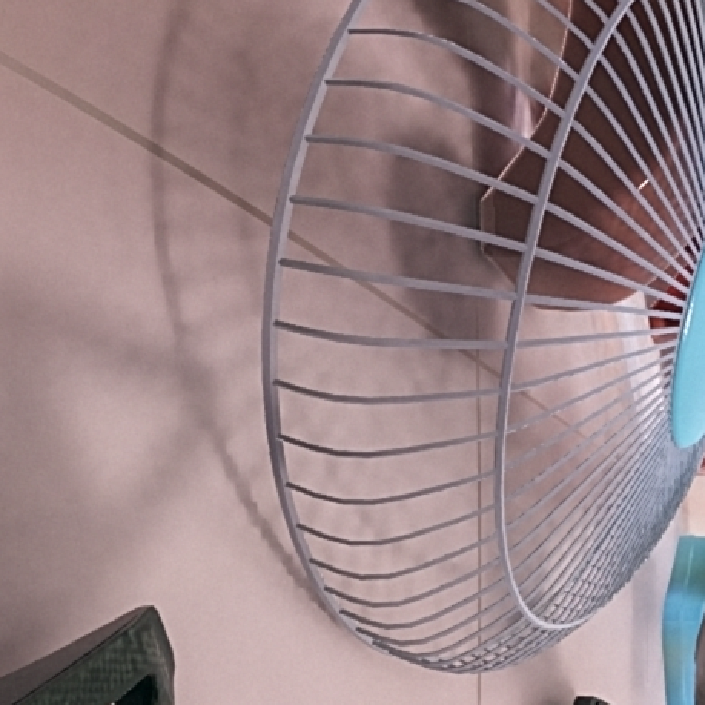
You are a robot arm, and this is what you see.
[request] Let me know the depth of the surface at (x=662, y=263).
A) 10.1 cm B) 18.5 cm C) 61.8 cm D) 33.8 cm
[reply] D
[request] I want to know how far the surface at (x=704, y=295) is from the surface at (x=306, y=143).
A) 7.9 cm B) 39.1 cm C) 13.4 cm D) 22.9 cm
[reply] C
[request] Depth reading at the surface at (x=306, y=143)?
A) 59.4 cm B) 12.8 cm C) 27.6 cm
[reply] B
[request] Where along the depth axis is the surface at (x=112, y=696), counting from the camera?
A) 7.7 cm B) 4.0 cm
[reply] A
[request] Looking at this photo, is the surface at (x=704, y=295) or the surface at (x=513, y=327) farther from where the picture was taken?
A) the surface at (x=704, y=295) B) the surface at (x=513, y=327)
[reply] A
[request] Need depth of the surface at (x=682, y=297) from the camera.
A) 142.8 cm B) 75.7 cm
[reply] B
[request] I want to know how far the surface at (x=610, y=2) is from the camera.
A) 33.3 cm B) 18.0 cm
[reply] A
